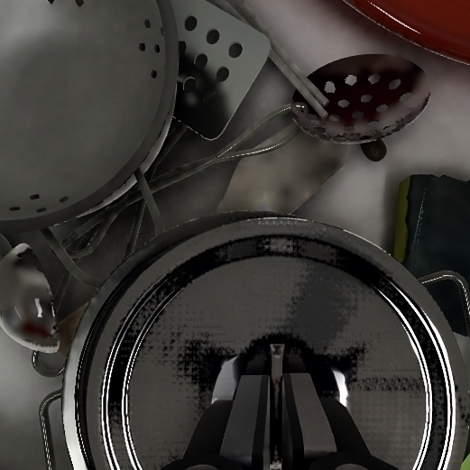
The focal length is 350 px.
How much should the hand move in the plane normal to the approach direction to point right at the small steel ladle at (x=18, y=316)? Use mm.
left: 77 mm, then up: 20 mm

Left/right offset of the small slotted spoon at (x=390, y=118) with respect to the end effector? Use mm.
right: 39 mm

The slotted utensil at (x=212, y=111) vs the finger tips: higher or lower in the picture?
higher

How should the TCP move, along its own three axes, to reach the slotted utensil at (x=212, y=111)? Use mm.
left: 22 mm, then up: 89 mm, then forward: 43 mm

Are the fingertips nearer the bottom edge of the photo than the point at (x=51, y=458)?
no

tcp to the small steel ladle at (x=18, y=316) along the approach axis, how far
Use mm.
18 mm

